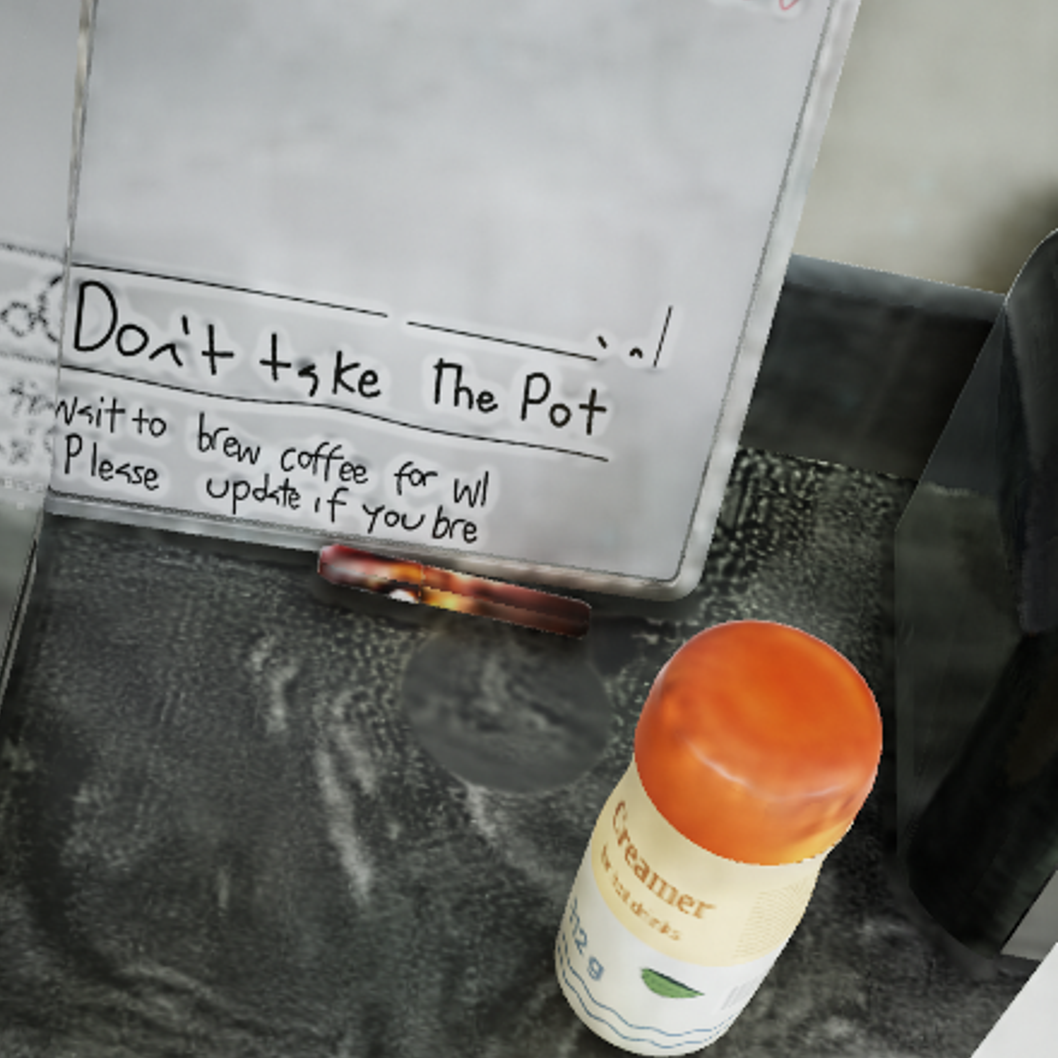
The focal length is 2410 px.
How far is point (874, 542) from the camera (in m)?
1.03
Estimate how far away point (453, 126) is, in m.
0.87
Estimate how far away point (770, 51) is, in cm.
85.5
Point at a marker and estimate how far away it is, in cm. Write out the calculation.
Location: (506, 604)
Endpoints: (421, 583), (588, 621)
Span in pixels = √((588 − 421)² + (621 − 583)²) = 171 px
Real span ≈ 6.8 cm
Depth = focal length × real span ÷ span in pixels = 2410 × 6.8 ÷ 171 = 95.8 cm
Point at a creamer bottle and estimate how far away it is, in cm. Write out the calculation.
Location: (686, 955)
Endpoints: (575, 877), (771, 964)
Span in pixels = √((771 − 575)² + (964 − 877)²) = 214 px
Real span ≈ 7.3 cm
Depth = focal length × real span ÷ span in pixels = 2410 × 7.3 ÷ 214 = 82.2 cm
